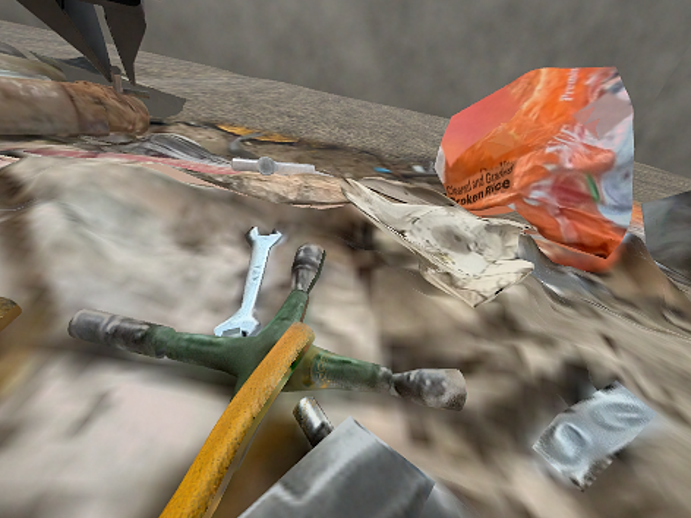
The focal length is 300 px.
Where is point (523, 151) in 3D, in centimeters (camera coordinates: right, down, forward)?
(23.7, -14.4, 39.3)

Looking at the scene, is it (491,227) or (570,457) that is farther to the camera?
(491,227)

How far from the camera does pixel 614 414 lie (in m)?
0.176

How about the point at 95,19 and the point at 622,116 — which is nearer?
the point at 95,19

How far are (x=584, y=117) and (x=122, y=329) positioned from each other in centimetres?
53.0

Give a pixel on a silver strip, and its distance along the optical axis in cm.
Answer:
(602, 430), 16.7 cm

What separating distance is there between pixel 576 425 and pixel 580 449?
0.015 meters

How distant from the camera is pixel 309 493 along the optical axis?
0.082 metres

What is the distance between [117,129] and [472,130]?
1.961ft

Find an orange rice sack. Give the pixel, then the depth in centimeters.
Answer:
[543, 126], 39.8 centimeters

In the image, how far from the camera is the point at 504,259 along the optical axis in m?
0.278

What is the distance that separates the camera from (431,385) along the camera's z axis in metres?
0.153

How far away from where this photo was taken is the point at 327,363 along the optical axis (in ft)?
0.501

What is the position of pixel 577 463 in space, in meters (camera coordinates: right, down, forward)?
(0.124, 0.109, 0.152)

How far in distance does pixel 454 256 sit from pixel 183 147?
18.92 inches

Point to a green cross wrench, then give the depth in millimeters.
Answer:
(101, 324), 152 millimeters

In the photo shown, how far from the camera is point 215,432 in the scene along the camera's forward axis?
10.8cm

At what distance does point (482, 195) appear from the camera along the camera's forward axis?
0.451 m

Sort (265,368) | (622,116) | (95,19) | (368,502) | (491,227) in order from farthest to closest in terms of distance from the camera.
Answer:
(622,116) > (491,227) > (95,19) > (265,368) > (368,502)

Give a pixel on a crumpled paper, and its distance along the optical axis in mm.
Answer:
[472,242], 305 mm

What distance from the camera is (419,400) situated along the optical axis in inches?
6.05
